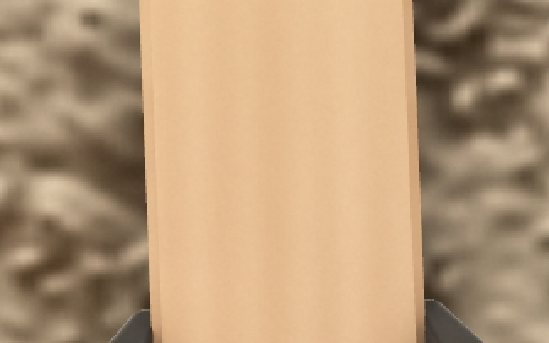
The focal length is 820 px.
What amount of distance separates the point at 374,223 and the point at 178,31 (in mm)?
34

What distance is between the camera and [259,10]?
101mm

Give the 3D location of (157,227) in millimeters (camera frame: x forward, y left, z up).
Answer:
(100, 14, -7)

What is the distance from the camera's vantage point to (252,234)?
0.101 m

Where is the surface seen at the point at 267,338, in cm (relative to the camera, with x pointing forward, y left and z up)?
(10.0, 0.1, -2.0)

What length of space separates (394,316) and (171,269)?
2.8 centimetres

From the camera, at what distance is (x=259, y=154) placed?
0.101 meters

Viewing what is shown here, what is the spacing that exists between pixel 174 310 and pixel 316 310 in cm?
1.7

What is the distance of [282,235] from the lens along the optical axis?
0.101 metres

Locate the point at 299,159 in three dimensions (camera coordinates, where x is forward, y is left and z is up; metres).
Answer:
(0.101, -0.003, 0.001)

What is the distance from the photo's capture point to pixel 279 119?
101 mm

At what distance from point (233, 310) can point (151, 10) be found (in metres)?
0.038

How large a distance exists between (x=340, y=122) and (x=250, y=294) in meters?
0.024

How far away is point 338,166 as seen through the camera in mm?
101

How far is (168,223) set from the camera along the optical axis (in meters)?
0.100

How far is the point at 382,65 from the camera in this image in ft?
0.333

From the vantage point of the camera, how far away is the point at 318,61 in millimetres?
101
